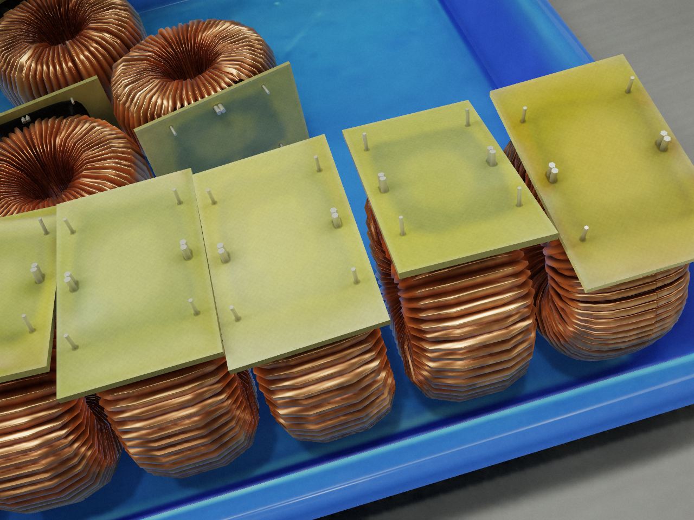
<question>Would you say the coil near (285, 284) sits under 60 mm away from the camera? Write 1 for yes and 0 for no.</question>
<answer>0</answer>
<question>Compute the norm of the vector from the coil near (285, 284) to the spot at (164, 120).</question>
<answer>97 mm.</answer>
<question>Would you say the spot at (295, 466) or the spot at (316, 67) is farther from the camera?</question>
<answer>The spot at (316, 67).</answer>
